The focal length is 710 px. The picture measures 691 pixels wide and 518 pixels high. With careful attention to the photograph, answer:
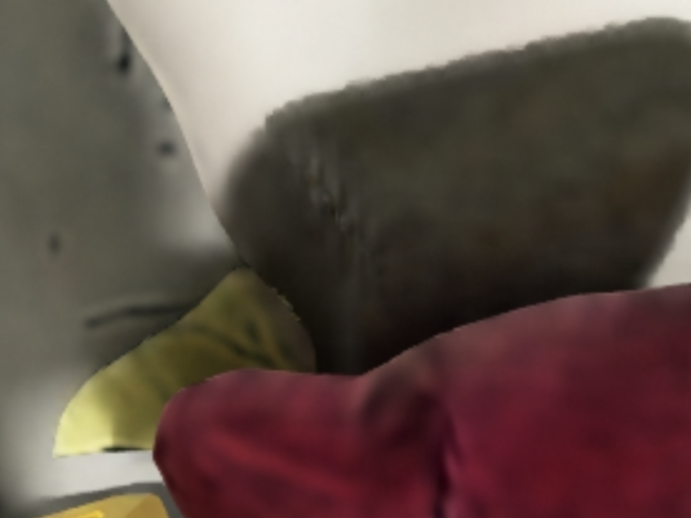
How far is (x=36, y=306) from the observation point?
3.56 inches

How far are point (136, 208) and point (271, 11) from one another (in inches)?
1.21

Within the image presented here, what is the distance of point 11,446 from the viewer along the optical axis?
0.103 m

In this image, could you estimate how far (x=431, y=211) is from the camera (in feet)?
0.207

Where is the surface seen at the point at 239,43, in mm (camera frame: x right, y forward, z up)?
(-11, 67, 21)

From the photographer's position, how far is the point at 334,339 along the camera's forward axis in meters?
0.083

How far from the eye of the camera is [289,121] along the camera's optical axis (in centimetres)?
7.0

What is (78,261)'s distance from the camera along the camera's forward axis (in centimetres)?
8.7

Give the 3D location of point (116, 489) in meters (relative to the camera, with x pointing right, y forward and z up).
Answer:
(-0.037, 0.105, -0.036)

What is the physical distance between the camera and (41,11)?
0.239 feet

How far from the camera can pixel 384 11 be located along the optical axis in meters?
0.061

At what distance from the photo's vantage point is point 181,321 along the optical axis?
8.5 centimetres

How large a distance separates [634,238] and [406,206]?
0.021 metres

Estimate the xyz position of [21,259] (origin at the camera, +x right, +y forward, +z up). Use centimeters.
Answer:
(-4.3, 8.7, 0.0)
